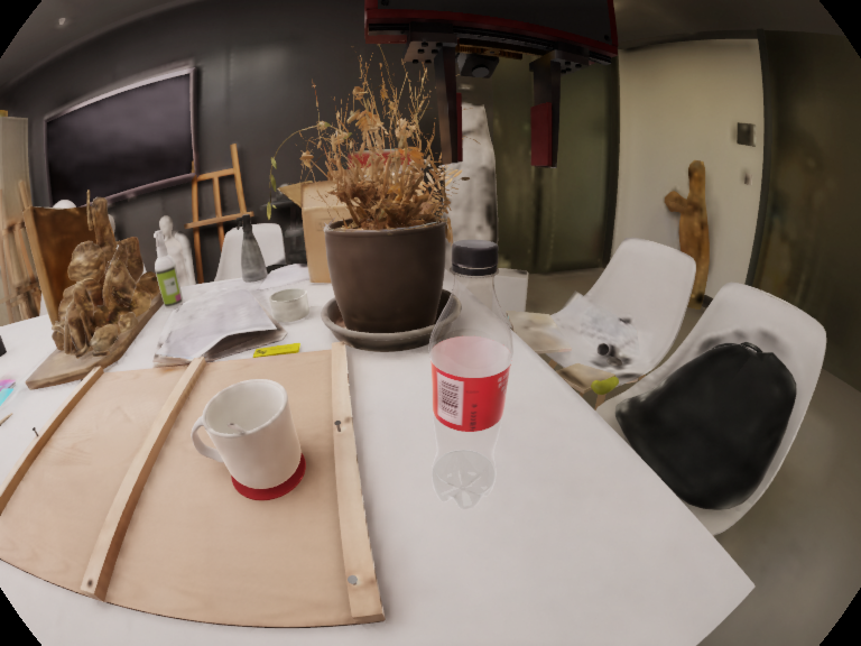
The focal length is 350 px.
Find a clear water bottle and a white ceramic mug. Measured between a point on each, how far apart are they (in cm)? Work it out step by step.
Clear water bottle: at (475, 366), depth ≈ 22.2 cm
White ceramic mug: at (276, 432), depth ≈ 28.1 cm
Gap across the image ≈ 18.1 cm
Depth gap = 28.1 − 22.2 = 5.9 cm
Distance = √(gap across the image² + depth gap²) = √(18.1² + 5.9²) = 19.0 cm
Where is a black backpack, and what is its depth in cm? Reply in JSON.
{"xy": [738, 409], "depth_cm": 46.9}
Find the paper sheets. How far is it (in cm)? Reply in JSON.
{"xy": [218, 330], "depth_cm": 61.0}
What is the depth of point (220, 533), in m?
0.247
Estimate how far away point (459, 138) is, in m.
0.176
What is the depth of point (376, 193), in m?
0.550
